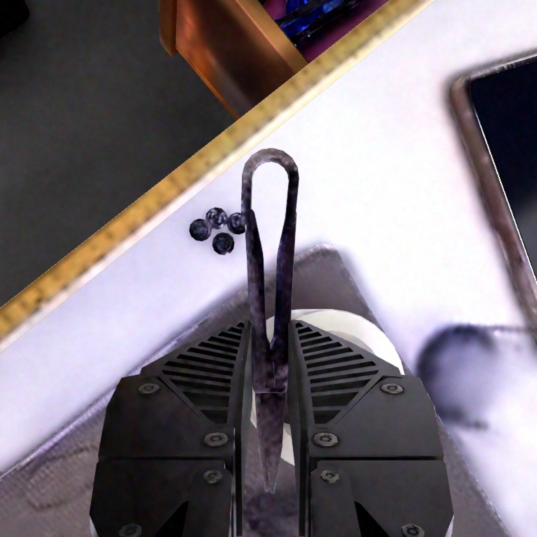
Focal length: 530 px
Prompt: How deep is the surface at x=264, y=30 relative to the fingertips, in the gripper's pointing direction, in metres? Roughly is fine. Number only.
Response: 0.19

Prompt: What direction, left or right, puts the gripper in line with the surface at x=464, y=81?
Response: right

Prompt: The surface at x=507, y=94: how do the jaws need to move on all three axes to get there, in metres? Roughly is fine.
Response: 0.12 to the right, 0.09 up, 0.13 forward

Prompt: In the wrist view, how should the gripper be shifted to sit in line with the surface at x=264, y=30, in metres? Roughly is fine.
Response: 0.00 to the left, 0.14 up

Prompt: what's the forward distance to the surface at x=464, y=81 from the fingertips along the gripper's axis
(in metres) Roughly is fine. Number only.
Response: 0.13

